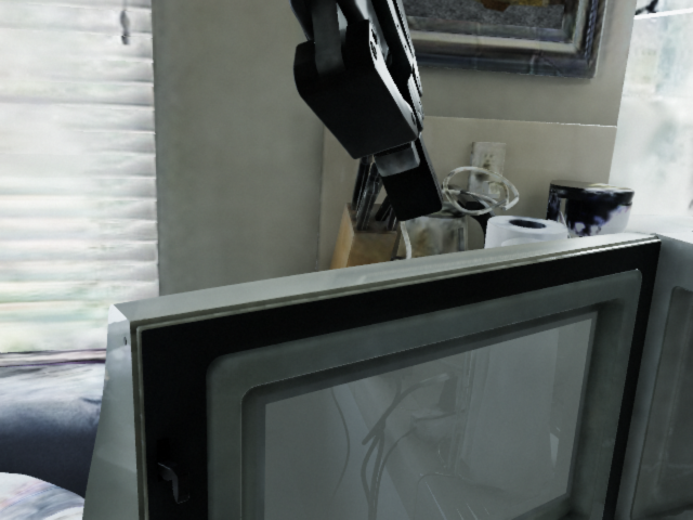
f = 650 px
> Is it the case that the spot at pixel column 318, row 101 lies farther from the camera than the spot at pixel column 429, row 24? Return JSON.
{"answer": false}
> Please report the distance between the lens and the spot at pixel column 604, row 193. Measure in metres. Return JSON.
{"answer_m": 1.25}
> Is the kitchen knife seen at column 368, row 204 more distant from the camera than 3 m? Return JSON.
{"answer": false}
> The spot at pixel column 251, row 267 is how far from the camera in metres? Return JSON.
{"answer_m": 1.34}
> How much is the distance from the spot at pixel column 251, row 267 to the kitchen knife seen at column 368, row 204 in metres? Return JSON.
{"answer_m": 0.35}
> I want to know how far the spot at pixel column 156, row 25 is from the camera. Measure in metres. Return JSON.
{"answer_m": 1.19}
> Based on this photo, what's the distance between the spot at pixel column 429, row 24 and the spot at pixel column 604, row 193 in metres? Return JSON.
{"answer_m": 0.47}
